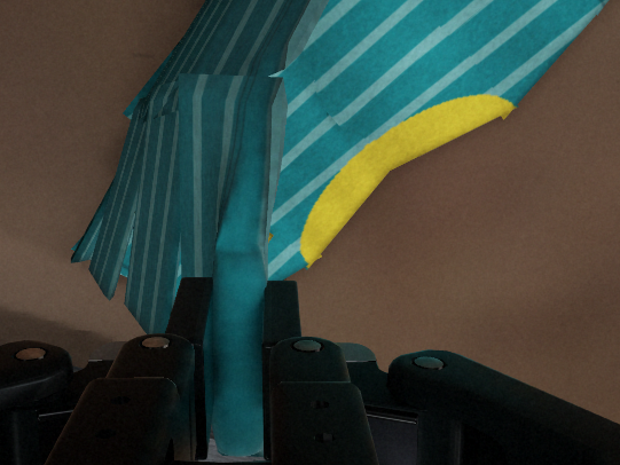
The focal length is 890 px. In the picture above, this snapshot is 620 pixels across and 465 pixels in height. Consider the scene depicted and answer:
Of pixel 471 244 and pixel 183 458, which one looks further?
pixel 471 244

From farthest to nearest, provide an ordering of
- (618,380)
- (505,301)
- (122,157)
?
(618,380), (505,301), (122,157)

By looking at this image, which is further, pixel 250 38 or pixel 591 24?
pixel 591 24

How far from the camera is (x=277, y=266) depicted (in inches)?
22.22

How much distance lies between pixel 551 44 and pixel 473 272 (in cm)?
16.0

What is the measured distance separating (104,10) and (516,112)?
0.835 feet

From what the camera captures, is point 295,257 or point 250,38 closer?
point 250,38

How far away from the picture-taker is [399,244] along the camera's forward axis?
581 mm

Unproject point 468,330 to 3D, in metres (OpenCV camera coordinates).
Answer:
(0.110, 0.068, 0.626)

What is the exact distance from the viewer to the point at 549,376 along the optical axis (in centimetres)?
66.0

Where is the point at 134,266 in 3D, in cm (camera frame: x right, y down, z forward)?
(-6.4, 1.2, 31.9)

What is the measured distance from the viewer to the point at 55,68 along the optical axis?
48.4 cm

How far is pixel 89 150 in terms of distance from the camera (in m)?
0.510

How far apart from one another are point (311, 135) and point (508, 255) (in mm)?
169

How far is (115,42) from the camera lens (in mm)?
484

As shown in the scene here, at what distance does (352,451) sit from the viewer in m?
0.099

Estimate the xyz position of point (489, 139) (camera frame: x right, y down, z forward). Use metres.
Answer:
(0.112, -0.058, 0.557)

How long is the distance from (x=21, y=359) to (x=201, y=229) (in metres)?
0.108

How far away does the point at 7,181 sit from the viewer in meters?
0.510

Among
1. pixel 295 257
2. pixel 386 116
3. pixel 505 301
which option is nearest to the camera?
pixel 386 116

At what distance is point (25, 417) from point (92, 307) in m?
0.443

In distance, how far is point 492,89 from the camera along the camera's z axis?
53.5 cm

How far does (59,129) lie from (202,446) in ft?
1.258
